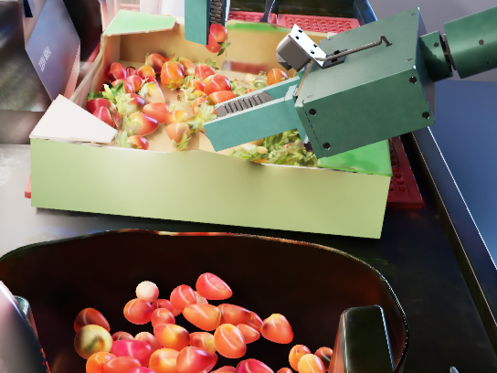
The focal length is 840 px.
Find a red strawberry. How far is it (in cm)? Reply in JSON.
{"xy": [216, 33], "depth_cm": 80.3}
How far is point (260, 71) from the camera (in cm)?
101.4
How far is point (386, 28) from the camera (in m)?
0.67
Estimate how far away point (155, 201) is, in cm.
76.9
